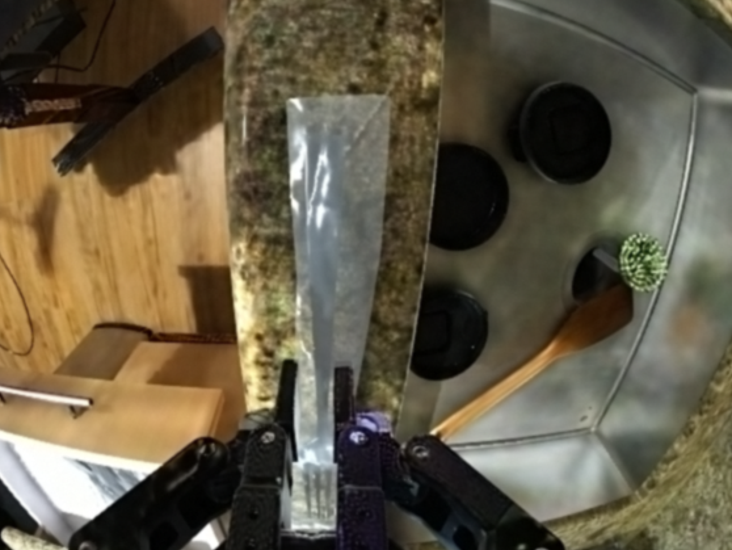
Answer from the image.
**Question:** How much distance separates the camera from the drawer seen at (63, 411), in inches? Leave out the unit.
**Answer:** 11.5

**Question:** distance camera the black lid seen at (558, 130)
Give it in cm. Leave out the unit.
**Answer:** 29.5

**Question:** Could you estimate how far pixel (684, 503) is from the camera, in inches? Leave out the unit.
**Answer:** 13.4

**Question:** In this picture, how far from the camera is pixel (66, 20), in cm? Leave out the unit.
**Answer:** 53.7

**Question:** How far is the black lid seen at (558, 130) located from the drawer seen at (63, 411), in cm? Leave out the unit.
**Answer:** 59.5

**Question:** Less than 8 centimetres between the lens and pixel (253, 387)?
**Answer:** no

